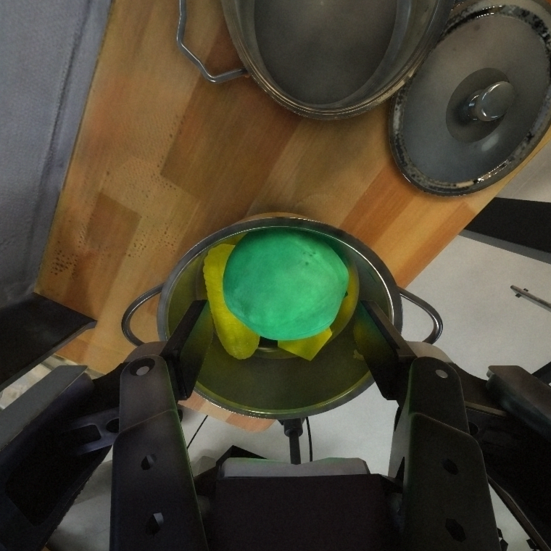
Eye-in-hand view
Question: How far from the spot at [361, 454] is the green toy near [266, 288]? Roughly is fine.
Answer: 156 centimeters.

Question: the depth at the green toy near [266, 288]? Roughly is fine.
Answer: 10 centimeters.

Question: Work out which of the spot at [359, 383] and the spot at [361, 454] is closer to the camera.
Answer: The spot at [359, 383].

